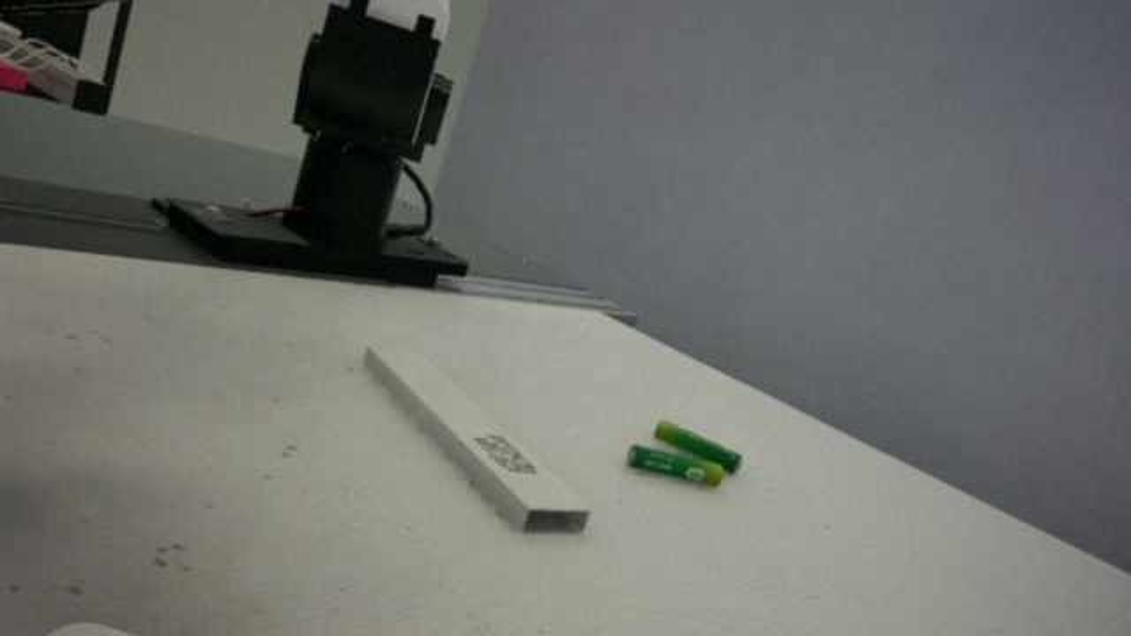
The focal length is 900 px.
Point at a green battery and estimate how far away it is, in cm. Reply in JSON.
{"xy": [663, 465], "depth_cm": 39.4}
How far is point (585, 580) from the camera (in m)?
0.28
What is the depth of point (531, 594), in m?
0.26
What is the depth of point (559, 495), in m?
0.31
